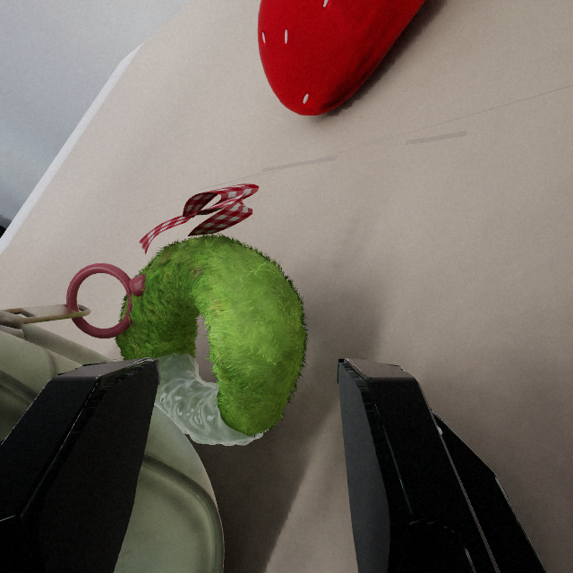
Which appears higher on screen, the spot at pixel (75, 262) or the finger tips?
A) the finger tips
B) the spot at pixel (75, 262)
B)
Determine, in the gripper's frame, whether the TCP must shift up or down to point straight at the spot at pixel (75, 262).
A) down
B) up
A)
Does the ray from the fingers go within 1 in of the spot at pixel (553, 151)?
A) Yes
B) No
B)
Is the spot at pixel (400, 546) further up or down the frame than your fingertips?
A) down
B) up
A)
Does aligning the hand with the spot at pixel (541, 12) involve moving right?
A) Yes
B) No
A)
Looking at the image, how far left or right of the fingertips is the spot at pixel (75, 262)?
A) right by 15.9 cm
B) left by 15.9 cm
B)
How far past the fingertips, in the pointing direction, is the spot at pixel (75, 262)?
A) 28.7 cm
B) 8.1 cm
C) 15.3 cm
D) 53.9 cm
A)
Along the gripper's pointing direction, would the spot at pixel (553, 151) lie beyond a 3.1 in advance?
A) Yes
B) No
B)
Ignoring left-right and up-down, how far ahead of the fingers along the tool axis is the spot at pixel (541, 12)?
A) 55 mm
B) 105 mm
B)
